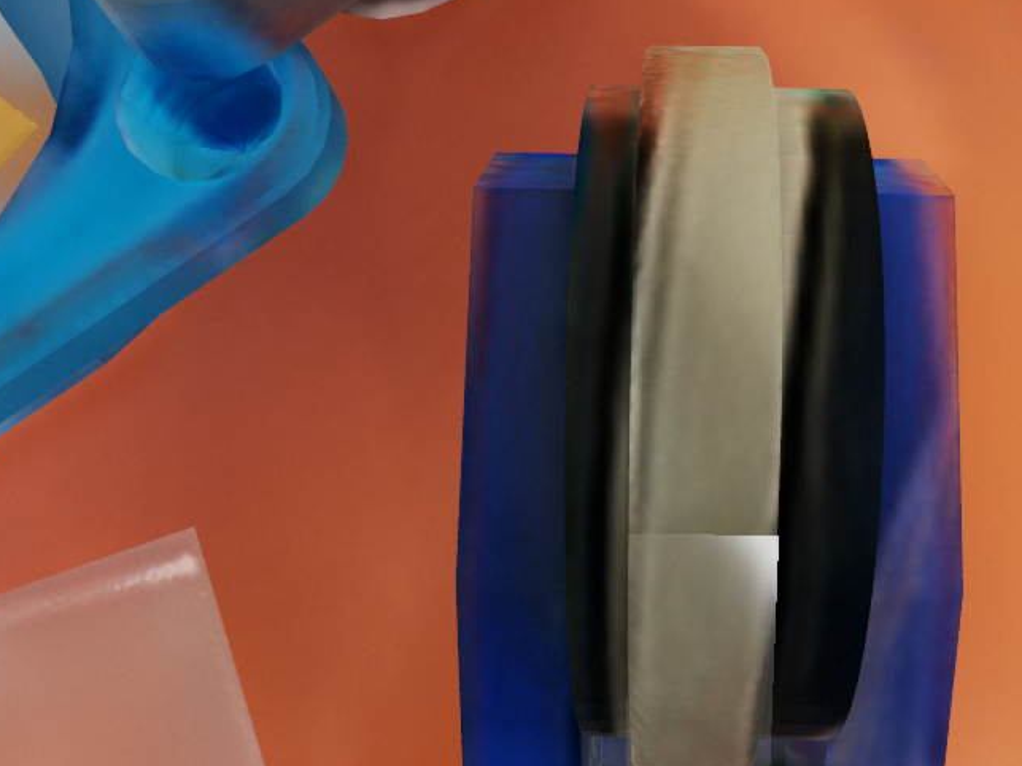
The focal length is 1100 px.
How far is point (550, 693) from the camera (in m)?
0.127
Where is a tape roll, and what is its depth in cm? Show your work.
Location: (760, 218)
Opposite edges: (564, 389), (885, 395)
Apparent span = √((885 - 564)² + (395 - 389)²) = 321 px
Physical span ≈ 2.7 cm
Depth = focal length · physical span / apparent span = 1100 · 2.7 / 321 = 9.3 cm
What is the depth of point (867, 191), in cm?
9.8
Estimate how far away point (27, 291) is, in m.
0.143
